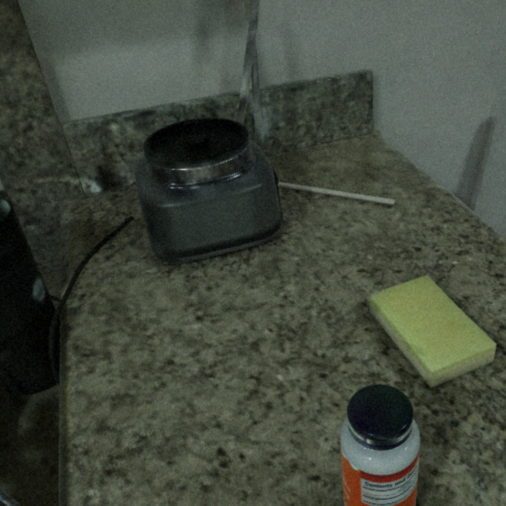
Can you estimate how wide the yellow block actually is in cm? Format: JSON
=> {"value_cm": 7.1}
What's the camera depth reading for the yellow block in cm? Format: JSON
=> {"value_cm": 51.8}
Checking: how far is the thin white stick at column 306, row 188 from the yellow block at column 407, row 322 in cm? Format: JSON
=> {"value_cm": 31.4}
